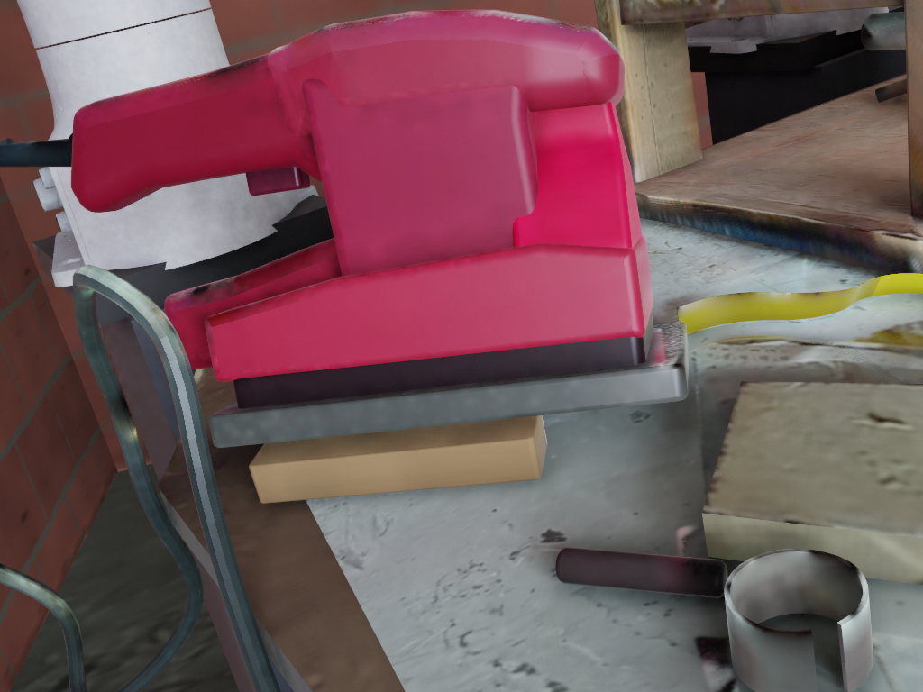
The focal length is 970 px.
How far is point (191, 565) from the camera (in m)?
0.383
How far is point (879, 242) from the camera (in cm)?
40.1
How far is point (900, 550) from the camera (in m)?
0.234
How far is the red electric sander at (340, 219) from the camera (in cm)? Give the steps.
Physical span ≈ 13.7 cm
Edge pixels: (320, 27), (363, 433)
Span in the image = √((363 − 320)² + (433 − 27)²) = 408 px
Distance from the camera = focal length × physical span / span in the image = 970 × 13.7 / 408 = 32.6 cm
